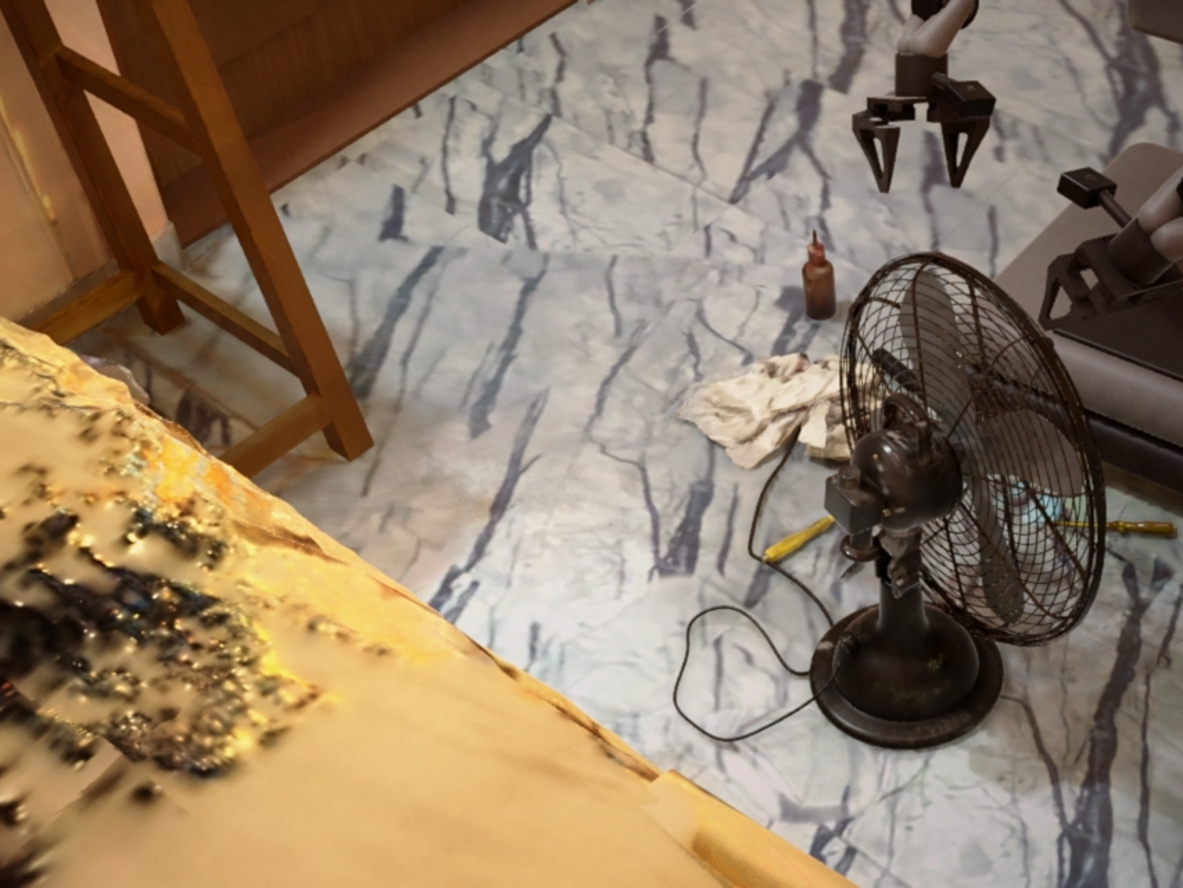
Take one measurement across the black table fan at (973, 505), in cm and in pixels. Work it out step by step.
True size ≈ 30.3 cm
Edge pixels: (825, 493), (1105, 517)
Apparent size = √((1105 − 825)² + (517 − 493)²) = 281 px
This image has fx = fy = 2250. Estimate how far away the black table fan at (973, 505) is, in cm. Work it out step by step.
Depth = focal length × true size ÷ apparent size = 2250 × 30.3 ÷ 281 = 242.6 cm
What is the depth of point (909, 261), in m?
2.48
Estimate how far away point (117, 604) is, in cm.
206.1
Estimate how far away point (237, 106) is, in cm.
374.2
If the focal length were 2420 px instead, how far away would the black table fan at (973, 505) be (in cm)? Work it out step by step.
Depth = focal length × true size ÷ apparent size = 2420 × 30.3 ÷ 281 = 260.9 cm
